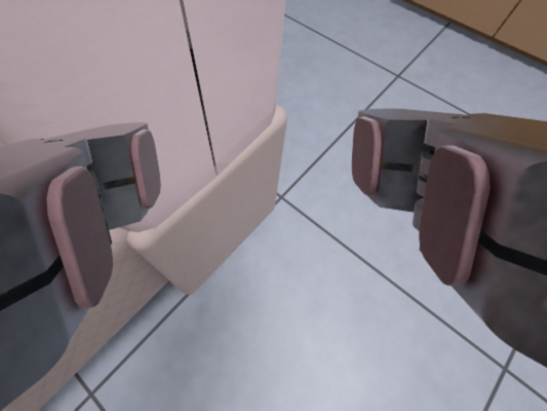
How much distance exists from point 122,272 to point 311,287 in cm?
43.3

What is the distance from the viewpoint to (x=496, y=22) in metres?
1.04

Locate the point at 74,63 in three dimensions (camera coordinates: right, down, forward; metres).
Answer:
(-0.123, -0.088, 0.182)

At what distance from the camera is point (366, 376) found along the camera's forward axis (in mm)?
648

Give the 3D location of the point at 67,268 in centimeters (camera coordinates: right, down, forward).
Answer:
(-4.1, 1.3, 5.8)

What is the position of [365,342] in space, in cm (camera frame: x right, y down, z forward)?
(19.5, 29.4, 67.6)

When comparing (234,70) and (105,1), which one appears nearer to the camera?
(105,1)

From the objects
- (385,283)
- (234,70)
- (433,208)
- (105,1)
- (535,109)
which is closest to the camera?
(433,208)

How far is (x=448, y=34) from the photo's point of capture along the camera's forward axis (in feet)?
3.76

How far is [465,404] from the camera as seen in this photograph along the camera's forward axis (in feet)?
2.10

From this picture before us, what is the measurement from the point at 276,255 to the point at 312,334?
0.19 metres

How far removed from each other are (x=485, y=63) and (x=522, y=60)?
5.13 inches

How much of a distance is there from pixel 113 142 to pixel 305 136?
0.84m

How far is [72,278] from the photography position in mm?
59

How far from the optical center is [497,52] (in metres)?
1.11

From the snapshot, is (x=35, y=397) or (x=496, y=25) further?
(x=496, y=25)

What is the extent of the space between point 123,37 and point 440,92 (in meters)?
1.06

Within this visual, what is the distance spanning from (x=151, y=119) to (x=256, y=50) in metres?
0.14

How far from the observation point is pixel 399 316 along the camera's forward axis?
704mm

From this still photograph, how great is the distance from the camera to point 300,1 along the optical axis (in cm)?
119.7

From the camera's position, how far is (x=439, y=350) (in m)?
0.68

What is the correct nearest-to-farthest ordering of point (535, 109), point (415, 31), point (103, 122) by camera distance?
point (103, 122), point (535, 109), point (415, 31)

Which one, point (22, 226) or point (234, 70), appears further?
point (234, 70)
